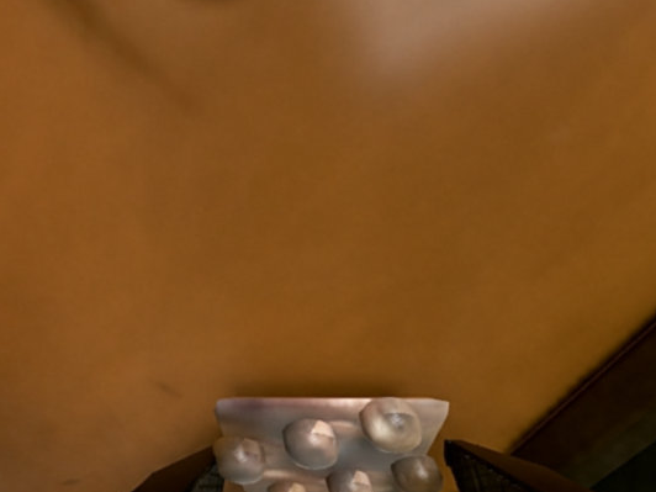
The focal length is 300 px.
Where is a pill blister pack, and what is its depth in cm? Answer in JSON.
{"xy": [396, 430], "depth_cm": 4.8}
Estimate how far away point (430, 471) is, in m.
0.060
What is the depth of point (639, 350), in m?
0.061
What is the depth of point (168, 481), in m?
0.044
